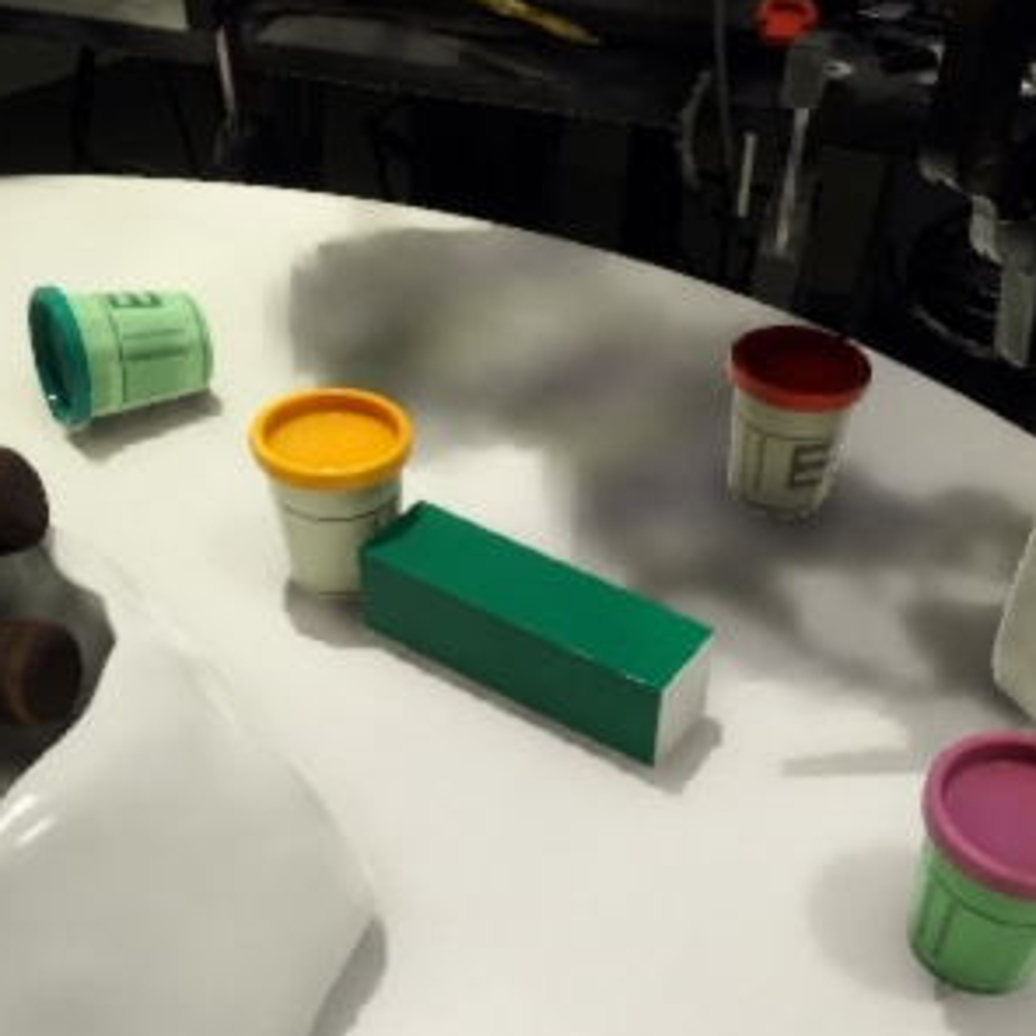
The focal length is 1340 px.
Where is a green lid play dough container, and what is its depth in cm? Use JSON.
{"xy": [117, 323], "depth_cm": 49.4}
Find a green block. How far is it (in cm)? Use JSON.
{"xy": [607, 635], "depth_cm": 39.9}
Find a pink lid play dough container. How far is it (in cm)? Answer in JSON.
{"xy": [946, 939], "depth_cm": 34.3}
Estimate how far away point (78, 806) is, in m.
0.29
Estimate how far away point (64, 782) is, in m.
0.29
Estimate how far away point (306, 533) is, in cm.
43.1
